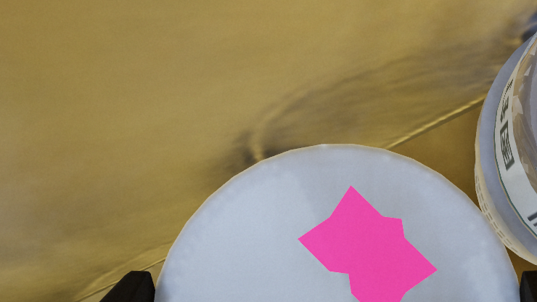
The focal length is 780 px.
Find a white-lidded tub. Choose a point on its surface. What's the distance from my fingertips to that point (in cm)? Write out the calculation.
Where the fingertips would meet: at (337, 295), depth ≈ 12.3 cm
White-lidded tub: at (353, 237), depth ≈ 12.2 cm
Ahead = object depth - fingertip depth = 12.2 - 12.3 = -0.1 cm
Right of the fingertips ≈ 0.2 cm
Down from the fingertips ≈ -0.9 cm
Straight-line distance = √(ahead² + right² + down²) = √((-0.1)² + 0.2² + (-0.9)²) = 0.9 cm
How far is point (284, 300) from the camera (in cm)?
12.0
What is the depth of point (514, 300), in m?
0.12
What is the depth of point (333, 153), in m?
0.12
